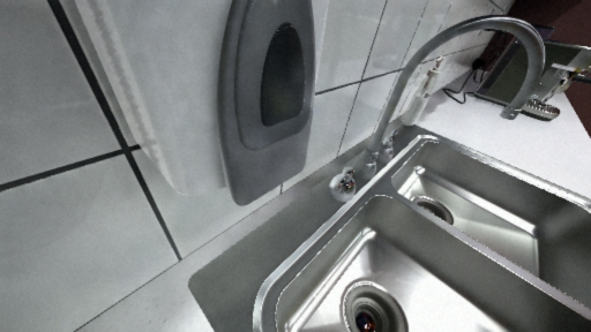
- Which is at a greater distance from the camera, the drip tray seen at (x=544, y=115) or the faucet spout seen at (x=524, y=93)?
- The drip tray.
- How far away does the dispenser lever seen at (x=252, y=149) sit from the point where this was shot?
- Approximately 12.4 cm.
- Compute the depth of the point at (x=222, y=221) in camera coordinates.
- Approximately 32.8 cm.
- Checking: how far is the filter holder seen at (x=586, y=80) from my camera right now?
- Approximately 90.4 cm.
- Give me the depth of the white soap bottle seen at (x=419, y=98).
- Approximately 68.4 cm.
- Is the faucet handle seen at (x=345, y=174) less than 60 cm away from where the picture was taken? Write 1 for yes and 0 for no.
- 1
- Which is further off, the point at (x=210, y=93) or the point at (x=365, y=265)?
- The point at (x=365, y=265).
- What's the distance between the faucet spout seen at (x=524, y=93) and the filter holder seen at (x=586, y=80)?
- Approximately 107.8 cm.
